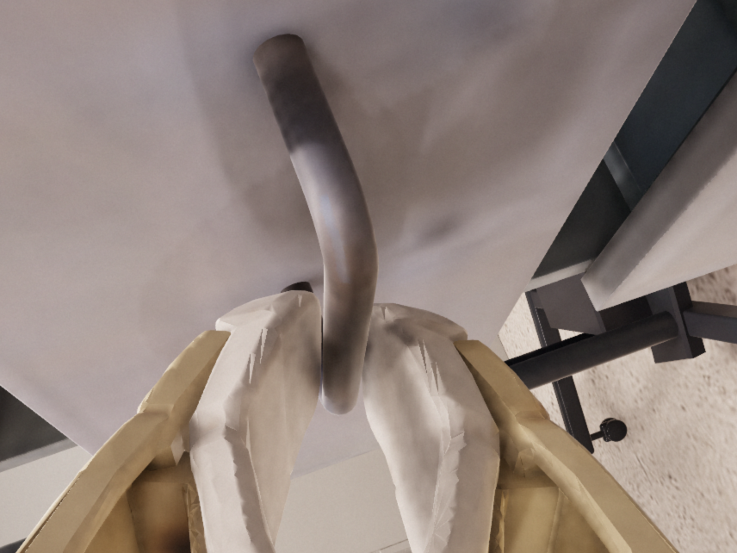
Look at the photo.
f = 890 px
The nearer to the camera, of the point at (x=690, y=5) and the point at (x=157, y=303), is the point at (x=690, y=5).
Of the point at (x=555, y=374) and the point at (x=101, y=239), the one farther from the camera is the point at (x=555, y=374).
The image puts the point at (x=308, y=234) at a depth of 17.4 cm.
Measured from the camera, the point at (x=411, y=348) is 13.9 cm away.
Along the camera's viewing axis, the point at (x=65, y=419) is 22.2 cm out.
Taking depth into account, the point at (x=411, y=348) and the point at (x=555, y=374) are 109.0 cm apart.
